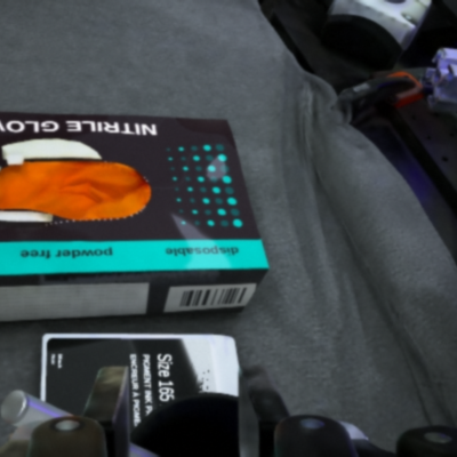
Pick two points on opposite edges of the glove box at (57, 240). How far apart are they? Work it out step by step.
True size ≈ 13.9 cm
Opposite edges: (57, 114), (57, 321)
Apparent size = 321 - 114 = 207 px
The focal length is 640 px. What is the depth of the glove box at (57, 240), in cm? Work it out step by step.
Depth = focal length × true size / apparent size = 640 × 13.9 / 207 = 43.0 cm
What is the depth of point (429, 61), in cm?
66.1
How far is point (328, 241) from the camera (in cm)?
49.1
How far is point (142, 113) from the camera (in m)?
0.54
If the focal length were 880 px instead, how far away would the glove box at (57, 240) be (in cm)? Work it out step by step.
Depth = focal length × true size / apparent size = 880 × 13.9 / 207 = 59.1 cm
